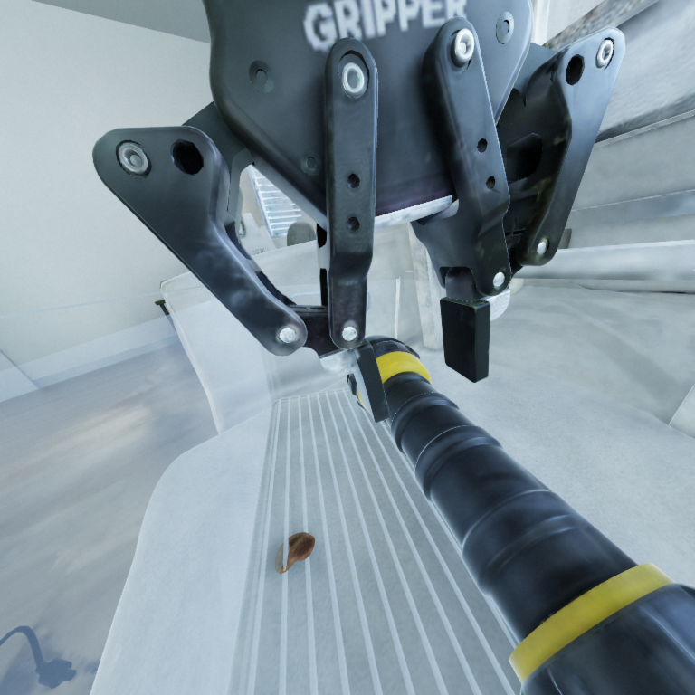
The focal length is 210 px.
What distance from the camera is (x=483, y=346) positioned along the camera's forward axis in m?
0.086

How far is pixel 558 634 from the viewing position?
1.91 inches

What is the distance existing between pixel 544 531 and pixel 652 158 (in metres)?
0.481

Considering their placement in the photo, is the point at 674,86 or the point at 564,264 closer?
the point at 674,86

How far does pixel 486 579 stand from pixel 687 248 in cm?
23.1

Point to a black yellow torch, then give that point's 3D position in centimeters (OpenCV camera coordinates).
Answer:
(569, 586), at (5.7, 6.2, 5.4)

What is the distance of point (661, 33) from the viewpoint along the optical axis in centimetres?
11.1

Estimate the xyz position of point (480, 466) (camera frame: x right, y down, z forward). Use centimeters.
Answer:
(5.3, 4.8, 8.4)

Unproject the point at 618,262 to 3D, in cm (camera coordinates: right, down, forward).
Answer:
(20.7, -6.5, 15.9)

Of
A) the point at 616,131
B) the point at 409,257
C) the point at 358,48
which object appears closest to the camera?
the point at 358,48

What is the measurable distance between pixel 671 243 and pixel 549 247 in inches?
6.44

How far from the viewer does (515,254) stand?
0.257ft

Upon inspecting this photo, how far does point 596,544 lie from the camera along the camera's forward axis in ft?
0.200

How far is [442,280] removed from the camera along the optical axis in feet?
0.305

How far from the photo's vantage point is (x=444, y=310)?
0.317 ft

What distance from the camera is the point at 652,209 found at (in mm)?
263

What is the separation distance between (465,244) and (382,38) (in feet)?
0.171

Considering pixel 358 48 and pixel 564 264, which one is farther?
pixel 564 264
